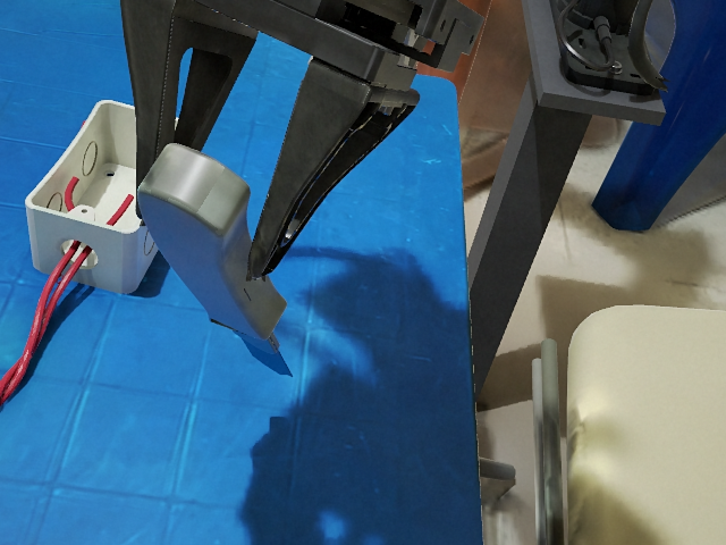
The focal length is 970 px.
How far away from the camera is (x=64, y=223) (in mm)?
480

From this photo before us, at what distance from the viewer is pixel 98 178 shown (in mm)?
566

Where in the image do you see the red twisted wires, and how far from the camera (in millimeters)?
[5,385], 448 millimeters

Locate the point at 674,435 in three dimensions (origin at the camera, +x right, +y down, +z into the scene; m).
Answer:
(0.211, 0.111, 0.656)

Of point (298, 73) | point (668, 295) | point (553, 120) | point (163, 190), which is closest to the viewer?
point (163, 190)

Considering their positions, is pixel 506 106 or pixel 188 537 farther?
pixel 506 106

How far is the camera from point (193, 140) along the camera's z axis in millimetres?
318

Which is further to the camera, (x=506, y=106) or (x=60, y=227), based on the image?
(x=506, y=106)

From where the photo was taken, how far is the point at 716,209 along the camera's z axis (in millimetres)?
1493

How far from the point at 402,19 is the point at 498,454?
0.873 m

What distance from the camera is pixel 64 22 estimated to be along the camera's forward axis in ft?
2.228

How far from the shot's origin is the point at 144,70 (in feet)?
0.941

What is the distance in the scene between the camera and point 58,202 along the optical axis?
1.699ft

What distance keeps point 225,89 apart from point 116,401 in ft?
0.641

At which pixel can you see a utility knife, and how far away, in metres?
(182,221), 0.281 metres

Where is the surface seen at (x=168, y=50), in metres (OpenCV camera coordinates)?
(-0.057, -0.064, 0.281)

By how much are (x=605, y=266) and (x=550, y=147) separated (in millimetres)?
539

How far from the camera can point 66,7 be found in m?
0.693

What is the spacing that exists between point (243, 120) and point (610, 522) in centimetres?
34.5
